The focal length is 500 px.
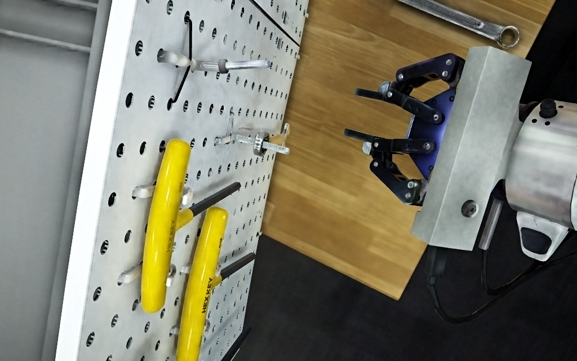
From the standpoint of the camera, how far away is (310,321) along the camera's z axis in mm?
1427

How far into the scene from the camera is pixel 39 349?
0.920 feet

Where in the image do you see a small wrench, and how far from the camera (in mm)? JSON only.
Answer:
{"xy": [258, 141], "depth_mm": 424}

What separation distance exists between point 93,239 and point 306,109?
0.419 metres

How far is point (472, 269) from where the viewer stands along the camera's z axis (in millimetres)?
1335

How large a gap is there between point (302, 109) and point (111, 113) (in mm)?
410

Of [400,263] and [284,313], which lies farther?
[284,313]

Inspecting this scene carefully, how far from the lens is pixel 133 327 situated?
31.6cm

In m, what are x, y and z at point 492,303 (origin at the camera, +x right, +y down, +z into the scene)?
(0.159, 0.096, 0.390)

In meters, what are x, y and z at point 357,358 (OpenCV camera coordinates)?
(0.196, 0.505, 1.416)

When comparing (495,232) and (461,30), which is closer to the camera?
(461,30)

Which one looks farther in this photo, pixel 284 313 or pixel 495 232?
pixel 284 313

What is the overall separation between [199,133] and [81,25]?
0.386ft

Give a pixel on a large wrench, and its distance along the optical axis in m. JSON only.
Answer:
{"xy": [435, 9], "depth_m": 0.578}

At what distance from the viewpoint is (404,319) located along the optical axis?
1381 millimetres

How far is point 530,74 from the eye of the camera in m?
1.260

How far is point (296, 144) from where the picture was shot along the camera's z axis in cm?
63.3

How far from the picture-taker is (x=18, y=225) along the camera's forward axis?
27.4cm

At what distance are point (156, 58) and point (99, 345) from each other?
159mm
